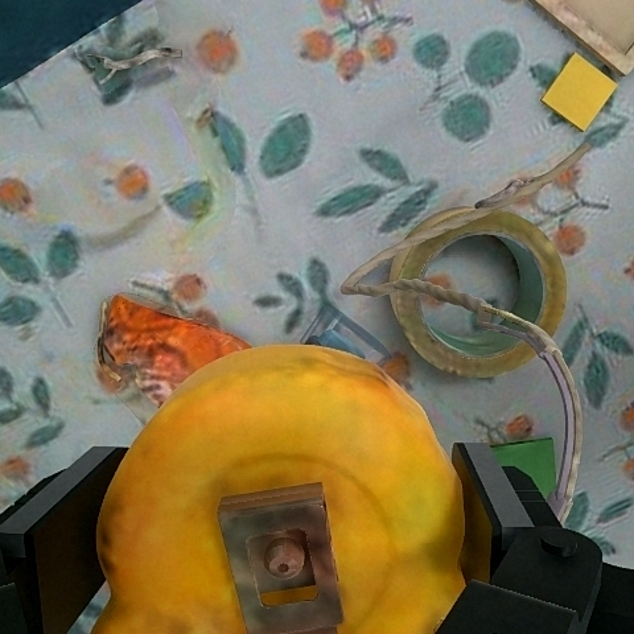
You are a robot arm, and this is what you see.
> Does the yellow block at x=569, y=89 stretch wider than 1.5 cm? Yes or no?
Yes.
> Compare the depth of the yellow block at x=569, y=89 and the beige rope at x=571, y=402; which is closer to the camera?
The beige rope.
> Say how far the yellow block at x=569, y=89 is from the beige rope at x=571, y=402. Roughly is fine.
~32 cm.
